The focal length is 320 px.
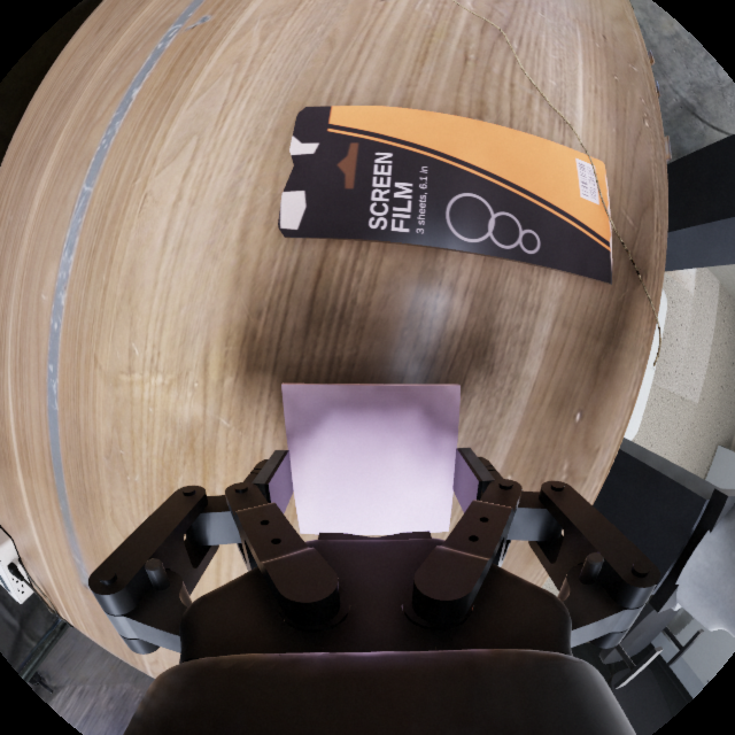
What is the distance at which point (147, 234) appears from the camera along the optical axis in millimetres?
165

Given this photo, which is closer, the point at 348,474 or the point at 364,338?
the point at 348,474

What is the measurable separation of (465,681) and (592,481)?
238mm

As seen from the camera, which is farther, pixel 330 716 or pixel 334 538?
pixel 334 538

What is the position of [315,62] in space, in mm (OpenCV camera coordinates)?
(-36, -210, 147)

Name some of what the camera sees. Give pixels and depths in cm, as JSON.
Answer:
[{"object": "purple sticky note", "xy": [385, 457], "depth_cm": 14.0}]

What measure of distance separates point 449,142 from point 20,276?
15.17 inches

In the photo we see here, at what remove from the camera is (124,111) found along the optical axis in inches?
5.85

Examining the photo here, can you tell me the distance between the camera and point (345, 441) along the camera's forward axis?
13.9 cm

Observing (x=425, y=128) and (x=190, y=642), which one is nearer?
(x=190, y=642)

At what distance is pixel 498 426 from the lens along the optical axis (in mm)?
180

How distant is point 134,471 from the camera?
0.19m

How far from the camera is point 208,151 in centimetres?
15.7

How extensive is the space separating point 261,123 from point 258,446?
205mm

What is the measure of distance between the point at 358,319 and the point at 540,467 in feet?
0.50

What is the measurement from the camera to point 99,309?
0.565 ft

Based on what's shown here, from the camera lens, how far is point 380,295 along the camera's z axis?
0.560 ft

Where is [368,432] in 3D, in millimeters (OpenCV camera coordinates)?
(0, 29, 139)
